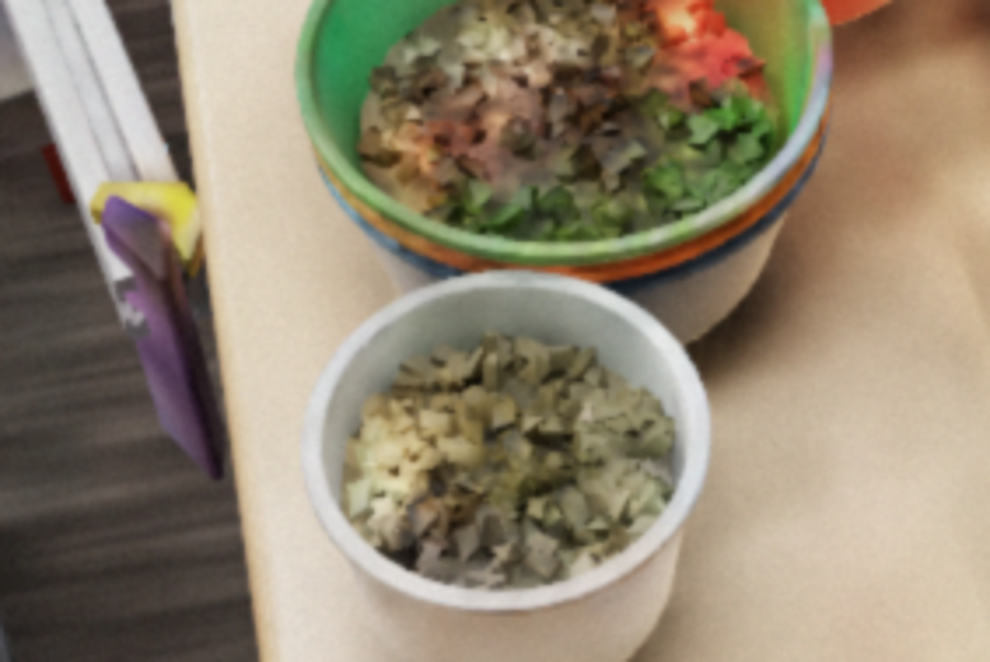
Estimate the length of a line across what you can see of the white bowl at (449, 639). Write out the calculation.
Physical size ≈ 8.3 cm
Edges: (305, 417), (682, 539)
Size in pixels = √((682 - 305)² + (539 - 417)²) = 396 px
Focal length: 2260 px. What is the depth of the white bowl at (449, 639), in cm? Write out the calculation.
Depth = focal length × physical size / size in pixels = 2260 × 8.3 / 396 = 47.4 cm
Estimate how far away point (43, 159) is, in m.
1.981
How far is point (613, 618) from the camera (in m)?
0.466
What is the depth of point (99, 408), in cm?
182.0
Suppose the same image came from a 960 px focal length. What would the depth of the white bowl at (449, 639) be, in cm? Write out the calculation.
Depth = focal length × physical size / size in pixels = 960 × 8.3 / 396 = 20.1 cm
